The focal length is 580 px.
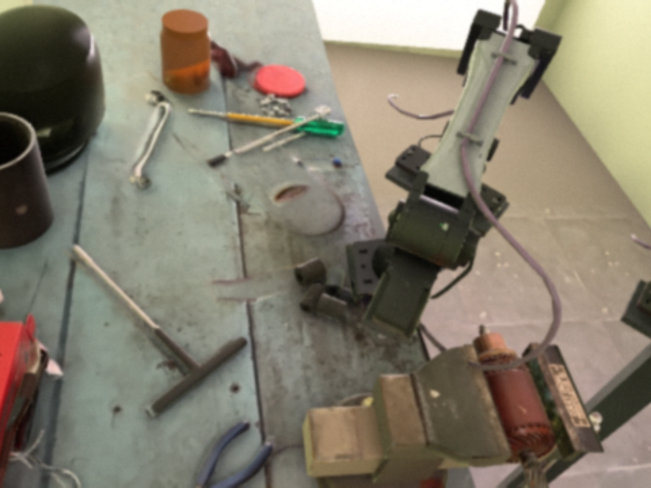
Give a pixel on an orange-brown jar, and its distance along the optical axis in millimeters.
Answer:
[183, 61], 1089 millimeters

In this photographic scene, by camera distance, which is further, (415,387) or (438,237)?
(415,387)

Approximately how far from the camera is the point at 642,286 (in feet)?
3.220

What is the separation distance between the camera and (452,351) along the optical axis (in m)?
0.652

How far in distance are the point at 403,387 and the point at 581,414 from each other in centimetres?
19.1

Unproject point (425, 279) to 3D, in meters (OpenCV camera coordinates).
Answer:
(0.103, 0.037, 0.600)

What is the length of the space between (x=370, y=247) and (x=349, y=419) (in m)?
0.209

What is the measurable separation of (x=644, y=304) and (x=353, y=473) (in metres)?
0.555

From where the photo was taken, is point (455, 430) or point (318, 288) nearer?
point (455, 430)

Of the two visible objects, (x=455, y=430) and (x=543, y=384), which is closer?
(x=455, y=430)

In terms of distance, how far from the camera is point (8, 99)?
32.48 inches

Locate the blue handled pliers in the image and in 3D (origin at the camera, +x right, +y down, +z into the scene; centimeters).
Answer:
(209, 462), at (-13.3, 25.2, 66.8)

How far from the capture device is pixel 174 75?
1.113 metres

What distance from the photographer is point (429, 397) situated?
62.1cm

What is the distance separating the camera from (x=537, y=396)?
0.631 m

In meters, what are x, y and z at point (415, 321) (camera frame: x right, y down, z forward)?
(0.095, 0.082, 0.615)

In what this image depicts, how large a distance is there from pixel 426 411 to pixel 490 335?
0.439ft

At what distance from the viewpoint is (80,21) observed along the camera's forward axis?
96.5 cm

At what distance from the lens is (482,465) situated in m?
0.589
